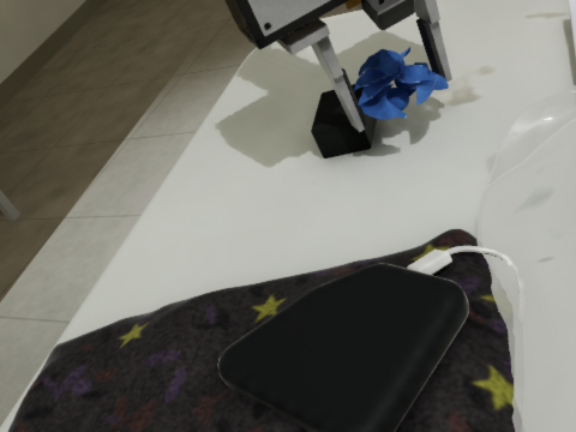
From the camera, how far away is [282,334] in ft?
1.18

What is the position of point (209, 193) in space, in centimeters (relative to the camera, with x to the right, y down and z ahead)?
(-6.0, -1.7, 56.9)

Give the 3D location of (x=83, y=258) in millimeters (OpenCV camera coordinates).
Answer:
(-581, 121, 2115)

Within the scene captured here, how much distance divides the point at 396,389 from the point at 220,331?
0.12 metres

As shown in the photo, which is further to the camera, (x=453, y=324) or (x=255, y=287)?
(x=255, y=287)

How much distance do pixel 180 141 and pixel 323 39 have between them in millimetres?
2015

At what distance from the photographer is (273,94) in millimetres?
653

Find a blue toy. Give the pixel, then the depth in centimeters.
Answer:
(381, 106), 48.2 centimeters

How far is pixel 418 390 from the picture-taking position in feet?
1.04

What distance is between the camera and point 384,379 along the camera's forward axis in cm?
31.4

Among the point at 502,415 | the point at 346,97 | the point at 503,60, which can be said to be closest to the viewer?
the point at 502,415

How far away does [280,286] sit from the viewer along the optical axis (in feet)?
1.38

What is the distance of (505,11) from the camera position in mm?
598

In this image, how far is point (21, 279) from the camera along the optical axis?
2169 mm

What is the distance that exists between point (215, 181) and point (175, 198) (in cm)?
3.5

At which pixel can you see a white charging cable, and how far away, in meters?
(429, 264), 0.366 meters

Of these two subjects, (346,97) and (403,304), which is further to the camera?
(346,97)

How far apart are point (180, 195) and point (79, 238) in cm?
171.2

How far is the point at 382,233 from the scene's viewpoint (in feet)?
1.49
